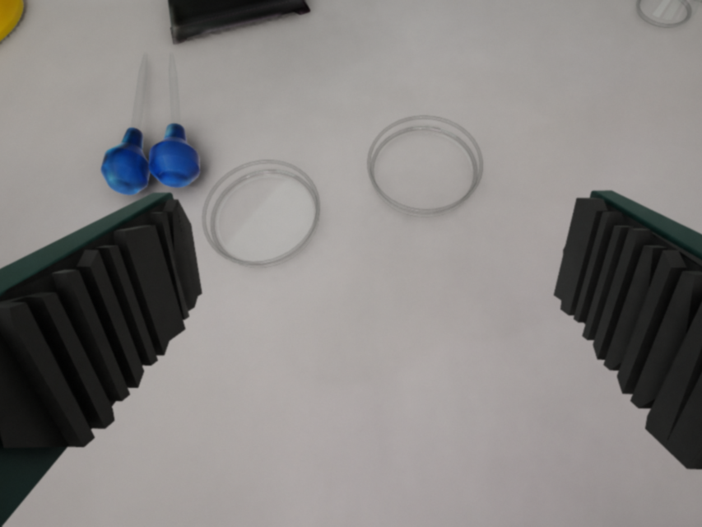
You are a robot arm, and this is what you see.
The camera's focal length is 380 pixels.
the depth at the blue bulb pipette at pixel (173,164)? 0.284 metres from the camera.
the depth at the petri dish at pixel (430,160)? 0.299 metres from the camera.
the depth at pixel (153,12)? 0.391 metres from the camera.
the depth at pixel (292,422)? 0.240 metres from the camera.
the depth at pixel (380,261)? 0.273 metres from the camera.
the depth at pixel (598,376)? 0.232 metres from the camera.
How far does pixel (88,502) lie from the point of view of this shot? 0.235 metres, roughly.
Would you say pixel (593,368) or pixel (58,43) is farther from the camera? The more distant is pixel (58,43).
